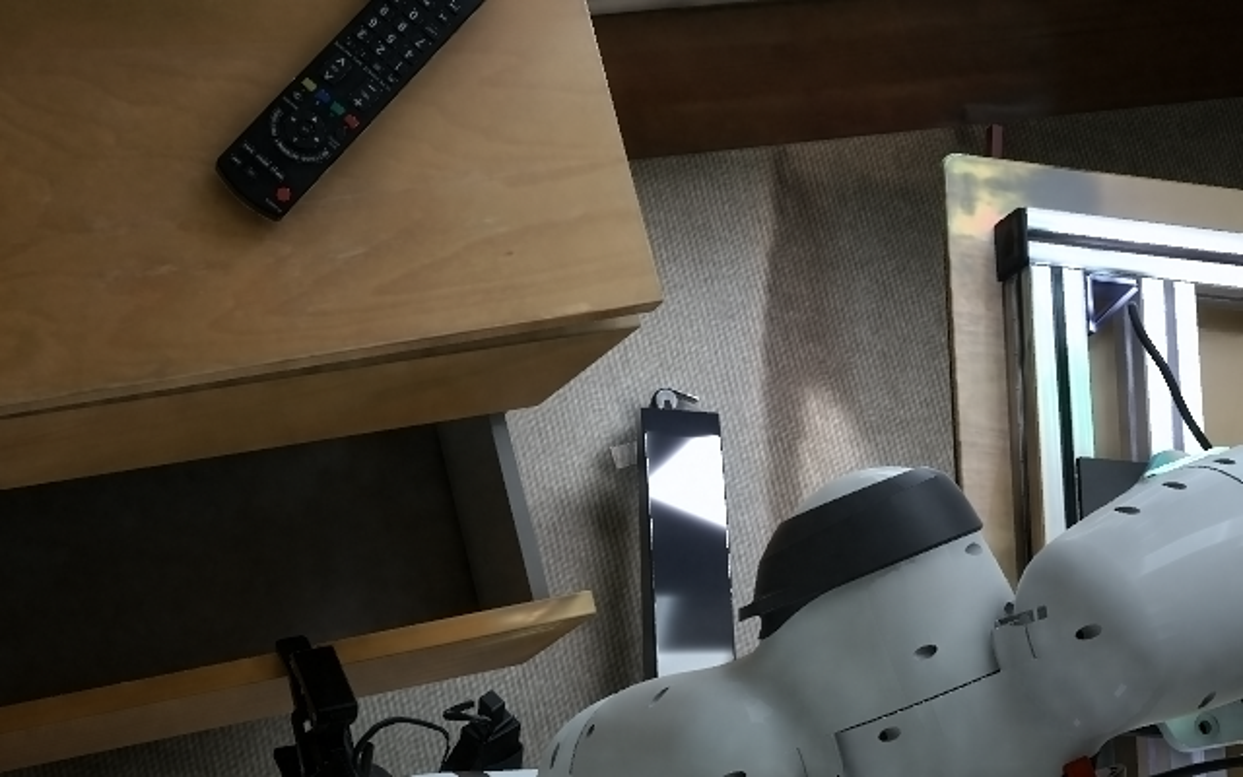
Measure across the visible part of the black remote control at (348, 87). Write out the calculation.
Physical span ≈ 5.0 cm
Edge pixels: (315, 56), (378, 115)
Apparent span = √((378 − 315)² + (115 − 56)²) = 86 px
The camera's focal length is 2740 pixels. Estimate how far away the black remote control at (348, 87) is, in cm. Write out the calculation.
Depth = focal length × physical span / apparent span = 2740 × 5.0 / 86 = 159.3 cm
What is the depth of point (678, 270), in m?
2.511
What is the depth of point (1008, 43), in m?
2.712
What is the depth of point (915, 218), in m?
2.607
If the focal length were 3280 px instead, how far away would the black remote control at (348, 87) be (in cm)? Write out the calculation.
Depth = focal length × physical span / apparent span = 3280 × 5.0 / 86 = 190.7 cm
